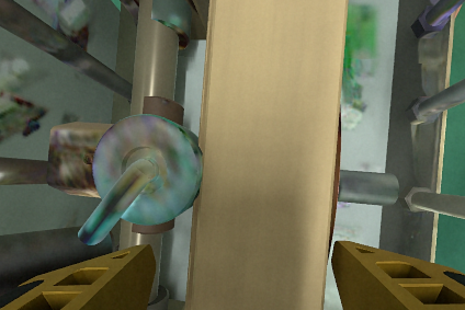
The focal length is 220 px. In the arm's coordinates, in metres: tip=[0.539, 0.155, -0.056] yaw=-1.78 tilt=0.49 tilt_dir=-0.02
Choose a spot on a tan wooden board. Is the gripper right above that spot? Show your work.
Tan wooden board: at (254, 43)
Spot straight below the gripper: (245, 242)
Gap right in the image ≈ 0.008 m
Gap up in the image ≈ 0.087 m
Image right, in the arm's axes = (cos(yaw), sin(yaw)) = (cos(-1.78), sin(-1.78)) = (-0.208, -0.978)
Image up, in the arm's axes = (-sin(yaw), cos(yaw)) = (0.978, -0.208)
Move = gap right · image right + gap up · image up = 0.008 · (-0.208, -0.978) + 0.087 · (0.978, -0.208) = (0.083, -0.026) m
Target = tip + move = (0.539, 0.155) + (0.083, -0.026) = (0.622, 0.129) m
Distance to move = √(0.083² + (-0.026)²) = 0.087 m
Lined up (within 0.02 m)? 0.087 ≥ 0.02, so no
